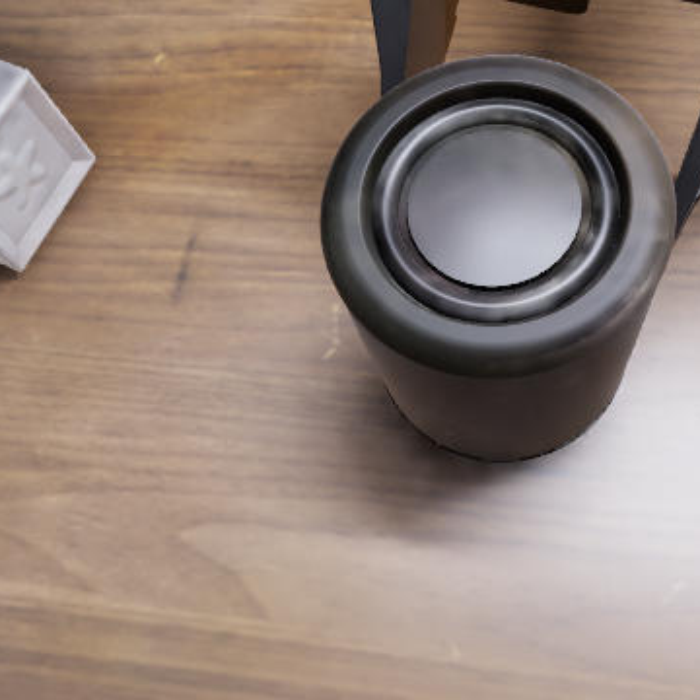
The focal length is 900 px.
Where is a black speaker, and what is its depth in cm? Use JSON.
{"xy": [489, 245], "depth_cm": 19.8}
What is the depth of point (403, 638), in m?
0.27
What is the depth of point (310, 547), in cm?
28.0
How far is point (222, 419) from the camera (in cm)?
29.8
